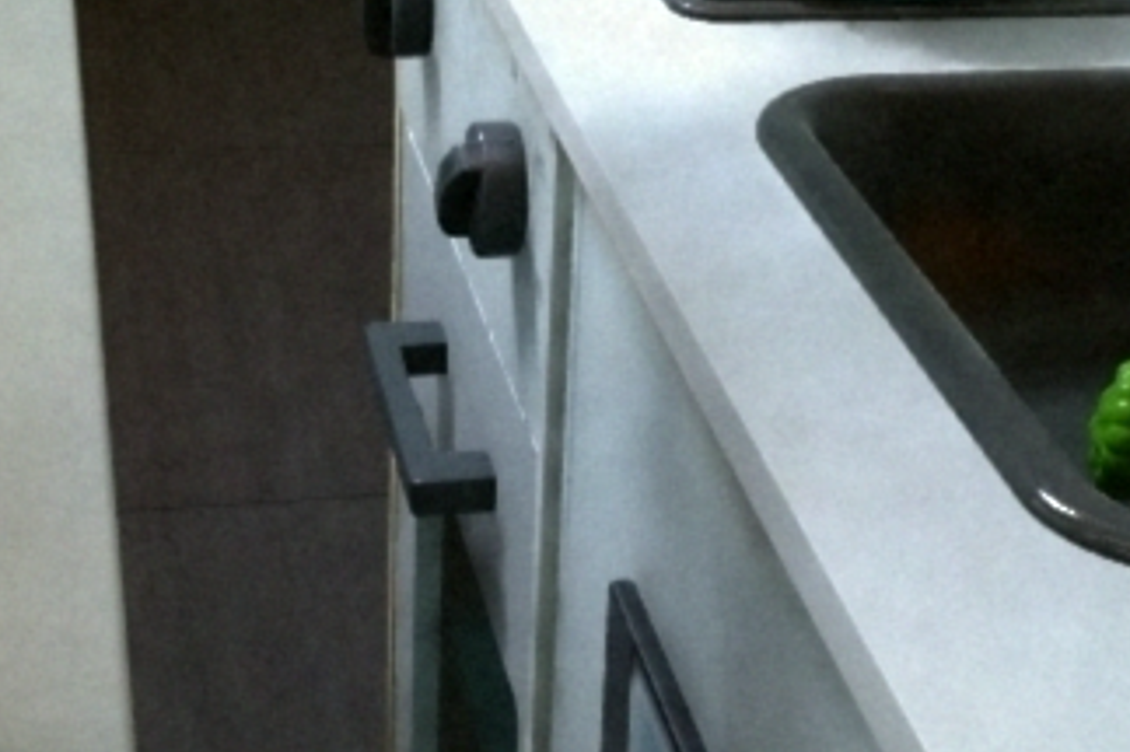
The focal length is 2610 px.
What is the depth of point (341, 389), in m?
1.73
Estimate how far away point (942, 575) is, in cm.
42.7
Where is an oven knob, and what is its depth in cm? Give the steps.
Pixel: (495, 187)
Endpoints: (481, 123), (481, 257)
Span in pixels = 257 - 123 = 134 px
True span ≈ 3.8 cm
Depth = focal length × true span / span in pixels = 2610 × 3.8 / 134 = 74.0 cm
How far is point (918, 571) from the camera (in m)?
0.43
